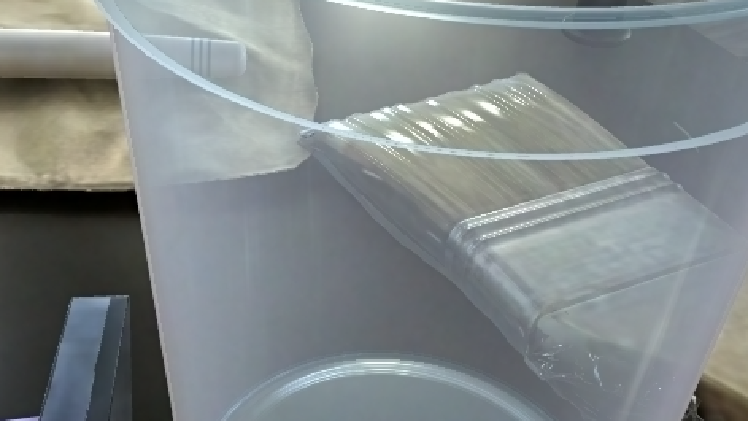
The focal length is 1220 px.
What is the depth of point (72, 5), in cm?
32.8
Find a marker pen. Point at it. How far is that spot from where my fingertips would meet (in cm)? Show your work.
Where the fingertips would meet: pixel (442, 314), depth ≈ 17.1 cm
Marker pen: pixel (48, 54), depth ≈ 28.9 cm
Forward = object depth - fingertip depth = 28.9 - 17.1 = 11.8 cm
Right of the fingertips ≈ -7.7 cm
Down from the fingertips ≈ -4.1 cm
Total distance = sqrt(forward^2 + right^2 + down^2) = sqrt(11.8^2 + (-7.7)^2 + (-4.1)^2) = 14.7 cm
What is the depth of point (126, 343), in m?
0.147
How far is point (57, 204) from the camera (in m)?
0.260
